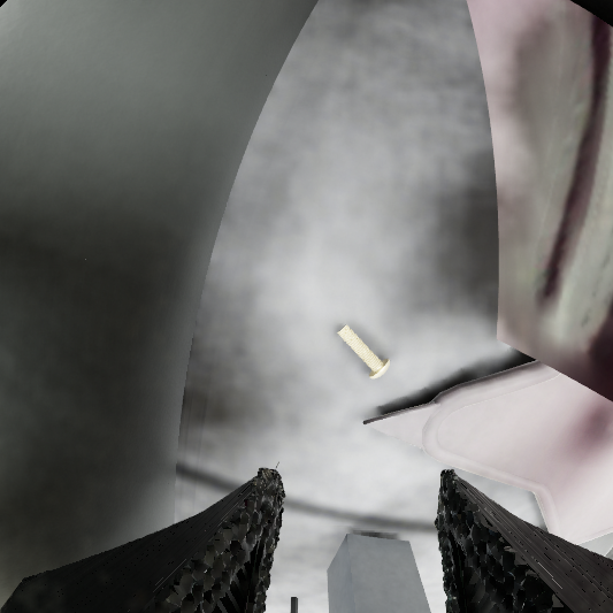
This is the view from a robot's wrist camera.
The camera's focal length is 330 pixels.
gripper cam: up or down to line up with the screw? Answer in JSON.
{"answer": "up"}
gripper cam: up or down to line up with the surface at (571, 36)? Answer in JSON.
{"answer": "up"}
gripper cam: up or down to line up with the surface at (520, 306)? Answer in JSON.
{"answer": "up"}
